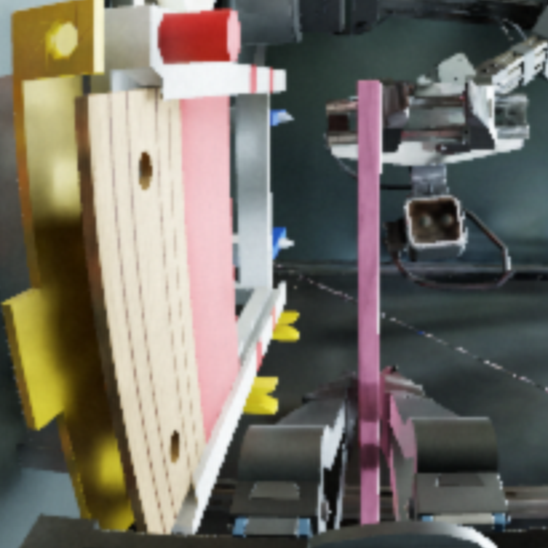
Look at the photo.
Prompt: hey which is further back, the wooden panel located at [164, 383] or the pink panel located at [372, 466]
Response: the wooden panel

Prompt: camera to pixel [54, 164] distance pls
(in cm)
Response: approximately 24 cm

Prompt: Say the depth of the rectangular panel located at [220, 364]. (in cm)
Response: approximately 40 cm

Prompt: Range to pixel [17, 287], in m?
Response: approximately 0.33 m

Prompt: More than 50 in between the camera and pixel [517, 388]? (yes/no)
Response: no

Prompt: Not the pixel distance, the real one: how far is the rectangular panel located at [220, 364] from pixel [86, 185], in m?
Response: approximately 0.22 m

